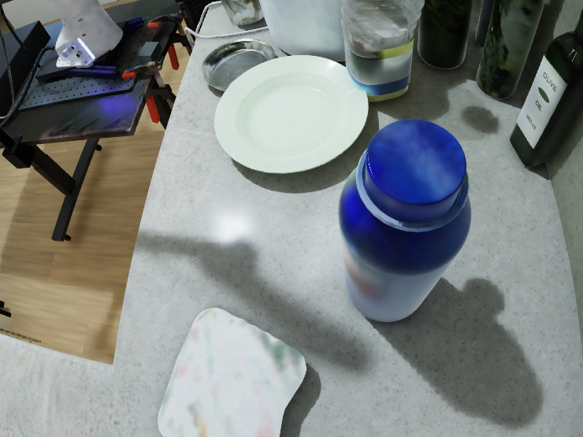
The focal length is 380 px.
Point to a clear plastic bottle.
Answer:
(373, 33)

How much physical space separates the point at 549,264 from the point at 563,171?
12.8 centimetres

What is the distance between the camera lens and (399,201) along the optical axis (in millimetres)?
201

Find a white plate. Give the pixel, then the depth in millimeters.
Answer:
[277,117], 582 millimeters

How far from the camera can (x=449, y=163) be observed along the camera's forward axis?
205mm

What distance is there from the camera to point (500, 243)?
0.44 meters

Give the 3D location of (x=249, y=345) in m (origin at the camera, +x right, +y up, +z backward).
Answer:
(-0.048, -0.144, -0.417)

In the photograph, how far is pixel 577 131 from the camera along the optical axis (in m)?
0.38

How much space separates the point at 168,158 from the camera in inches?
23.17

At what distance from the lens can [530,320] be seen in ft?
1.30

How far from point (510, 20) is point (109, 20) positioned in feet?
3.06

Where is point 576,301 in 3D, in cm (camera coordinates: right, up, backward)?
(36.2, -11.3, -39.0)

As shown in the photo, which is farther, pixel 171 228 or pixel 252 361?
pixel 171 228

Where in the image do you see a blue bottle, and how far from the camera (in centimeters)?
[399,166], 20.9 centimeters

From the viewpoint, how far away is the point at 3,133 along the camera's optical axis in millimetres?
795

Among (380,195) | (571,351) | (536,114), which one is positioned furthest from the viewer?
(536,114)

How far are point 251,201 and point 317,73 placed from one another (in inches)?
9.44

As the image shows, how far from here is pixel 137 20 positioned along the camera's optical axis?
3.042 feet

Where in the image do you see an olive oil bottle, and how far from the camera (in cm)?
[579,71], 30.9 cm

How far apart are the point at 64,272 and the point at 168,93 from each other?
1.19m

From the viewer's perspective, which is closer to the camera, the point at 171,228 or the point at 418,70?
the point at 171,228
